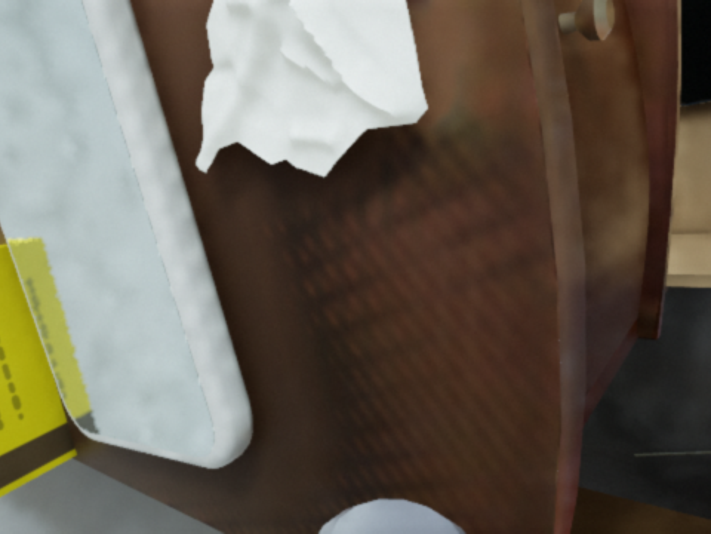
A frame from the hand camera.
In this image, the depth of the surface at 98,166 is roughly 225 millimeters.
The rounded rectangular slab at 128,260 sits 231 millimeters from the camera.
A straight line from the surface at 62,9 to the rounded rectangular slab at 128,260 would be 99 millimeters long.
